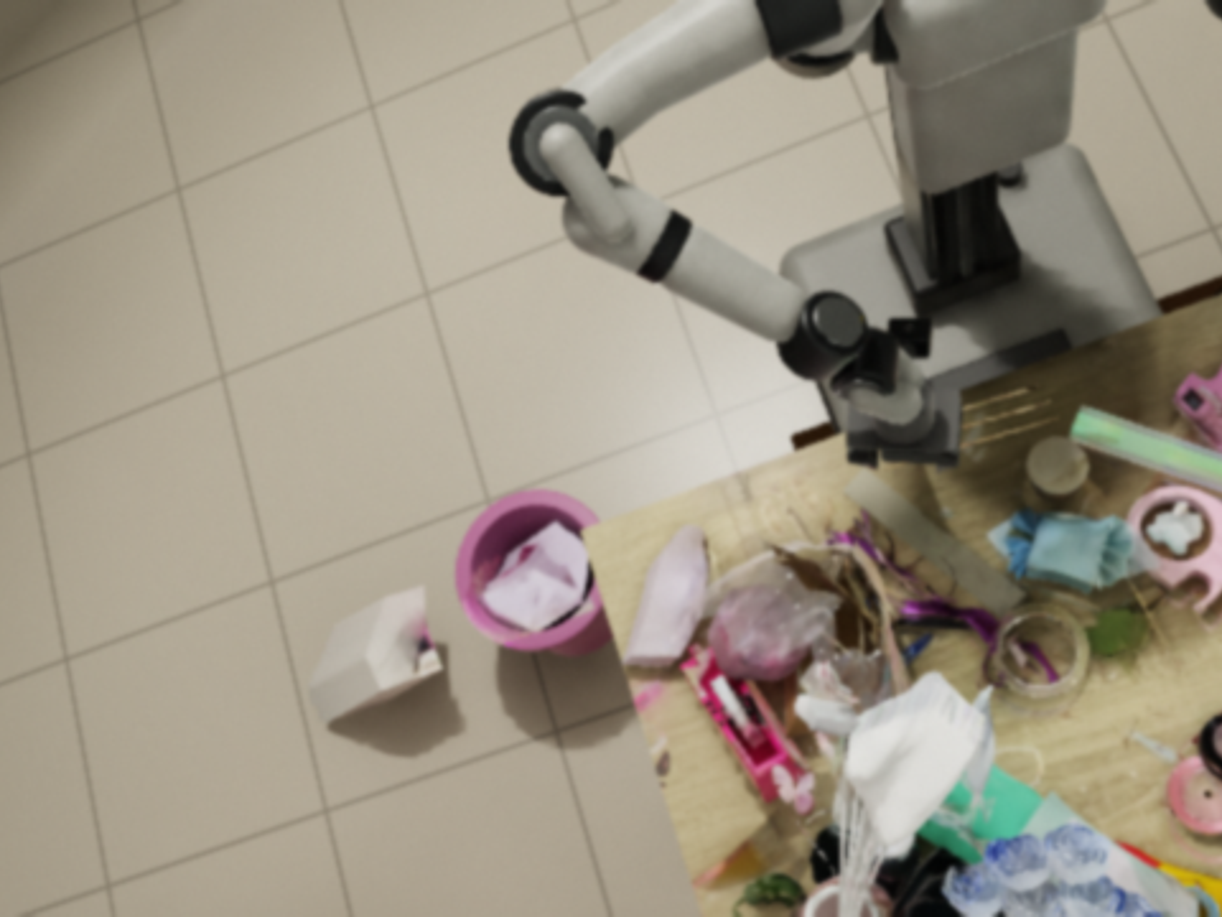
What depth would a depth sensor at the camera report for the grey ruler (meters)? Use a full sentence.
The z-distance from the camera to the grey ruler is 1.70 m.
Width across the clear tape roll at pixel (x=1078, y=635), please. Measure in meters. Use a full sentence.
In reality, the clear tape roll at pixel (x=1078, y=635) is 0.10 m wide.
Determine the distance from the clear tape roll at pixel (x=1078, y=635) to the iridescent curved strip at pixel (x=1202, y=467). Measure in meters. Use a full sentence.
As the crow flies, the clear tape roll at pixel (x=1078, y=635) to the iridescent curved strip at pixel (x=1202, y=467) is 0.21 m.
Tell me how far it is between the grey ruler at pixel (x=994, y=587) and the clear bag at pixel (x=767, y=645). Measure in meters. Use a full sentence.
As the crow flies, the grey ruler at pixel (x=994, y=587) to the clear bag at pixel (x=767, y=645) is 0.25 m.
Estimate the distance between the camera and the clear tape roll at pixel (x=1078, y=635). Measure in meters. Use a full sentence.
From the lens, the clear tape roll at pixel (x=1078, y=635) is about 1.65 m away.
